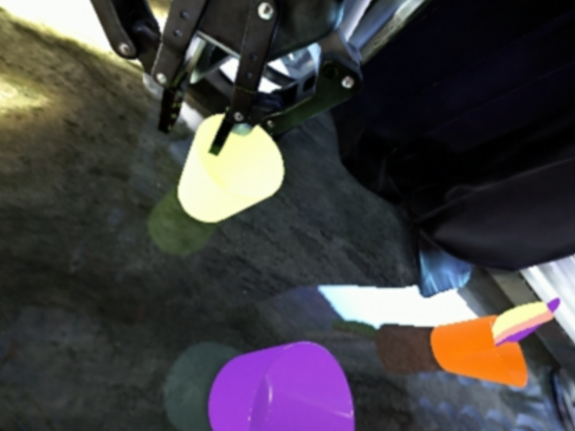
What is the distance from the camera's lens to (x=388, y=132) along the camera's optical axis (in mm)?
463

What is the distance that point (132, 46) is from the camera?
115mm

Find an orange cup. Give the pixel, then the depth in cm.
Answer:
(475, 360), 34.2 cm

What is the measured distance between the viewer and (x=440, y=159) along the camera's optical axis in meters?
0.44

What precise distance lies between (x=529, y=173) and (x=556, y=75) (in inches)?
5.46

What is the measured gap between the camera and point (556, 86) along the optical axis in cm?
35.6

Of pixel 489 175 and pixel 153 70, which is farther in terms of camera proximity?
pixel 489 175

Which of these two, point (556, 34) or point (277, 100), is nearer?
point (277, 100)

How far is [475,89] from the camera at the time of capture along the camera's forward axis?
0.37 meters

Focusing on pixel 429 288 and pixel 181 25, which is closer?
pixel 181 25

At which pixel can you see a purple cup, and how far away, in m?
(267,408), 0.226 m

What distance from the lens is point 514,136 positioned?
15.15 inches

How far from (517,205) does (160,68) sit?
1.559 ft

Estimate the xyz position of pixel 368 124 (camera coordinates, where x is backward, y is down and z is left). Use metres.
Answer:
(-0.483, -0.176, -0.154)

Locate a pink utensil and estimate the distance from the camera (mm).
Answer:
(539, 320), 284 mm

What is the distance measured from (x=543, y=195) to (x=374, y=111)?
0.27 meters

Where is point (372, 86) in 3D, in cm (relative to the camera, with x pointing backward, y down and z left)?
(-45.6, -23.5, -15.5)

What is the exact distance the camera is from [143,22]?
121 mm

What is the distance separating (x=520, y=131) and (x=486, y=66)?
0.11m

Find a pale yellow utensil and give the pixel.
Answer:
[514,320]

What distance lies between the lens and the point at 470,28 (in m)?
0.35
